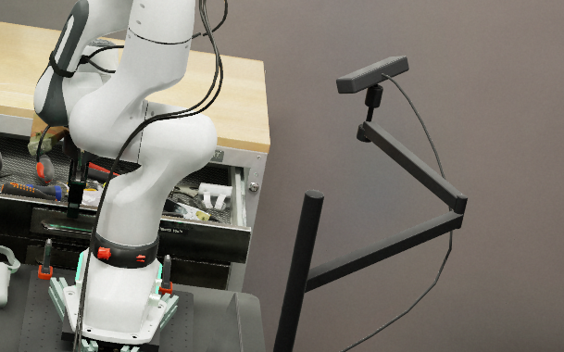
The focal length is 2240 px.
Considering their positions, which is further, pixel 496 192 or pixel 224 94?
pixel 496 192

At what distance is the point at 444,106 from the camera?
521.9cm

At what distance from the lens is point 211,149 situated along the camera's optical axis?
12.668 ft

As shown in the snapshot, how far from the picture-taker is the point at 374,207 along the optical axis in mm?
5315

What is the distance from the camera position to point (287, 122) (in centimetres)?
522.4

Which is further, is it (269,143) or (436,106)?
(436,106)

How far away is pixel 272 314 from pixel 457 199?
1.498 metres

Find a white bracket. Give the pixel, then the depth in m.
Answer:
(219, 192), 4.494 m

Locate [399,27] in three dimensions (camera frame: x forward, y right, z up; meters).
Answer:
(5.138, 0.269, 0.340)

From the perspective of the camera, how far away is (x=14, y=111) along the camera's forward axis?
4.487 m

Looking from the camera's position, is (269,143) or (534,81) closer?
(269,143)

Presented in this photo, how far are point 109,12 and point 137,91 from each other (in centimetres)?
20.3

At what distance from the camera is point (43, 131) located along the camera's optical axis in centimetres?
417.1

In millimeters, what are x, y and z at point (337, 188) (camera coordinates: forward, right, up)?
(5294, 131, -29)

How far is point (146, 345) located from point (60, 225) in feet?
1.604

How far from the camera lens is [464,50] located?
5165 millimetres

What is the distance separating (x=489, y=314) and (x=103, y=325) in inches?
68.98

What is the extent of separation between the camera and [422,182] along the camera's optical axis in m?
4.082
